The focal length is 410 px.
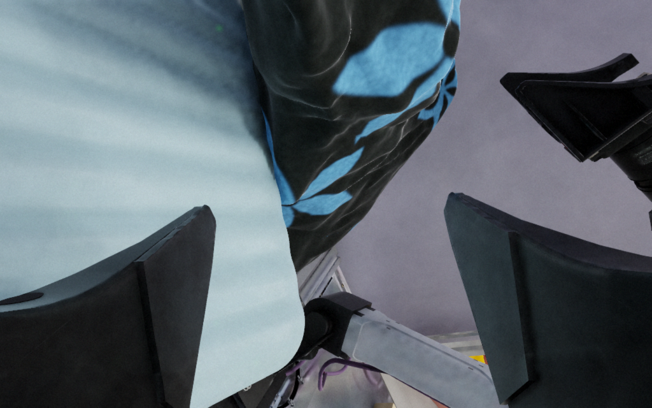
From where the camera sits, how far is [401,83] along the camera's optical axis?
0.244 meters

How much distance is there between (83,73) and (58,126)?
0.106 feet

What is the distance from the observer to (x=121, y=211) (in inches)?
7.37

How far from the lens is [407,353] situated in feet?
1.574

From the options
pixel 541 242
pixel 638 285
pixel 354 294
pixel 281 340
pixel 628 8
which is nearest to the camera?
pixel 638 285

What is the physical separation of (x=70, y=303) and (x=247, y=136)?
0.222m

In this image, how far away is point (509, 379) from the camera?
11.0 centimetres

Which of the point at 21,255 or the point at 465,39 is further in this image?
the point at 465,39

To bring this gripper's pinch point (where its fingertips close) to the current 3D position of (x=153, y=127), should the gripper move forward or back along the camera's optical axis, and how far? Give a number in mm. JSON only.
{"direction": "forward", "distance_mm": 69}

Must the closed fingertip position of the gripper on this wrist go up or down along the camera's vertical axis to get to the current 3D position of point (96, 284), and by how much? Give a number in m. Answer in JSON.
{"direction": "down", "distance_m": 0.019}

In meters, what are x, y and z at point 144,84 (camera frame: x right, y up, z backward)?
(-0.096, 0.064, -0.217)

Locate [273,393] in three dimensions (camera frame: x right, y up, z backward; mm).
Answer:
(-75, -269, -579)

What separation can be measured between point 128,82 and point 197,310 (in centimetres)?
13.7

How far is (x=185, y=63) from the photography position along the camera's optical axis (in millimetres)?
252

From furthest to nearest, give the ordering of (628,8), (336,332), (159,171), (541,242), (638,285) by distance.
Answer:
(628,8) → (336,332) → (159,171) → (541,242) → (638,285)

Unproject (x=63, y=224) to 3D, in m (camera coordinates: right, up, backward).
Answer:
(-0.104, -0.008, -0.162)

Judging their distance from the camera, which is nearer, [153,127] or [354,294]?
[153,127]

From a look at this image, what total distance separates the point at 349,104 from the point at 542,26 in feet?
1.683

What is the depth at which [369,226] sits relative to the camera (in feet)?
2.737

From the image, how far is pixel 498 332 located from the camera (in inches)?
4.47

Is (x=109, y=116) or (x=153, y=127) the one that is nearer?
(x=109, y=116)

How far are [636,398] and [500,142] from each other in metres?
0.678

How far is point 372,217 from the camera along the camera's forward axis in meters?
0.824

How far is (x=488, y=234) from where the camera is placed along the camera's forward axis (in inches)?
4.46

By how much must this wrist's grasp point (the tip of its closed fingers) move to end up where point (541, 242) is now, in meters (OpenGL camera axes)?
(0.048, -0.012, 0.052)

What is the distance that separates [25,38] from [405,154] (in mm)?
366

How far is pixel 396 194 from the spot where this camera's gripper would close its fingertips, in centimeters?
65.6
